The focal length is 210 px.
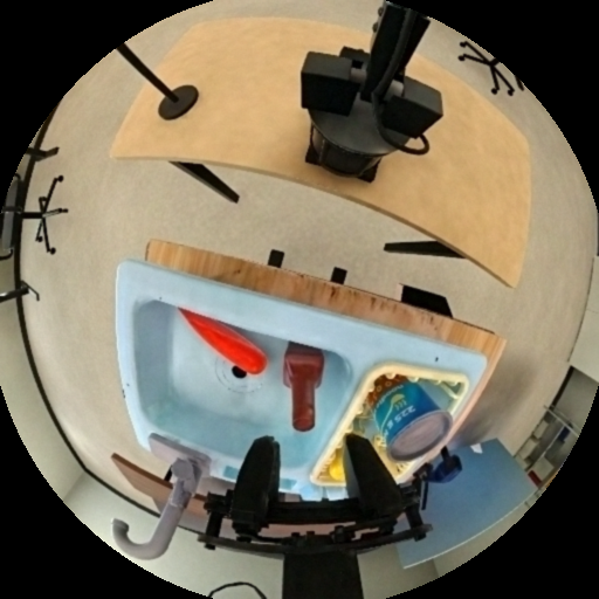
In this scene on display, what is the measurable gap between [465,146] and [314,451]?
1.589ft

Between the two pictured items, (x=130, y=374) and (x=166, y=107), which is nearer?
(x=130, y=374)

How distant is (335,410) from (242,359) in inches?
3.87

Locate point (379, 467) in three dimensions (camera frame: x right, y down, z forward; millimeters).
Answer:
(39, 82, 77)

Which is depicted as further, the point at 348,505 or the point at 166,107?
the point at 166,107

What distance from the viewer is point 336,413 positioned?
0.175m

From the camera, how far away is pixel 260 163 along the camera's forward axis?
0.749 ft

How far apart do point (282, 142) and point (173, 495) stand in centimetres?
41.3

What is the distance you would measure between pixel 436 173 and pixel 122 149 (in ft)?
1.651

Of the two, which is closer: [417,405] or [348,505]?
[348,505]

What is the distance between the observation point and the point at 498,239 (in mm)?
243

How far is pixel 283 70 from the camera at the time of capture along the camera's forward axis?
7.43 inches

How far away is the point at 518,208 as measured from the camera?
0.227 meters

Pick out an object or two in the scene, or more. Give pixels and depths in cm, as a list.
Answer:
- orange red carrot [228,341]: 19.2 cm
- yellow dish rack [388,370]: 15.2 cm
- blue clamp [438,475]: 26.5 cm
- gray faucet spout [185,498]: 13.8 cm

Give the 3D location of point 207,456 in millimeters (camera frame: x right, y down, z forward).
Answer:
(-108, 185, 188)

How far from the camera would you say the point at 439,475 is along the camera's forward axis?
263 mm

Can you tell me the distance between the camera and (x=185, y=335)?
8.60 inches

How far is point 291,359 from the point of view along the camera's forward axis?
170 millimetres
